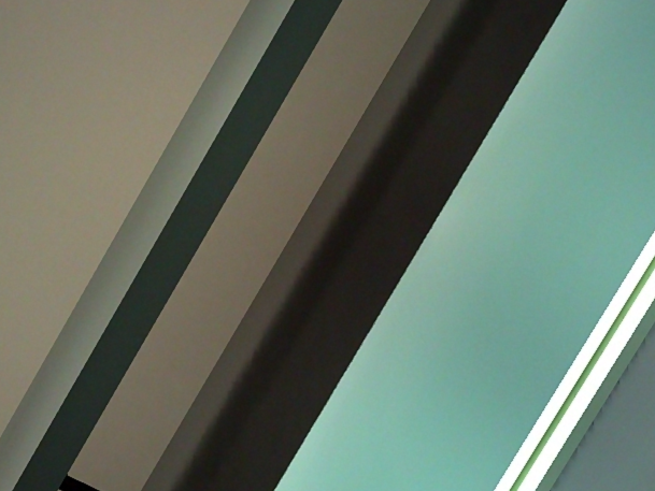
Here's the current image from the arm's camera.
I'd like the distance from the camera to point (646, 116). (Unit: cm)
~69.9 centimeters.
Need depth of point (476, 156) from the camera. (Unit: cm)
~94.2 centimeters.
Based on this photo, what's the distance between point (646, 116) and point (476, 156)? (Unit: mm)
~254 millimeters.
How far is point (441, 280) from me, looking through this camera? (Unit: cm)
~86.8 centimeters.
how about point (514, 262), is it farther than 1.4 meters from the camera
No.
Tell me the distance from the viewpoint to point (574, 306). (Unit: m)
~0.656 meters.
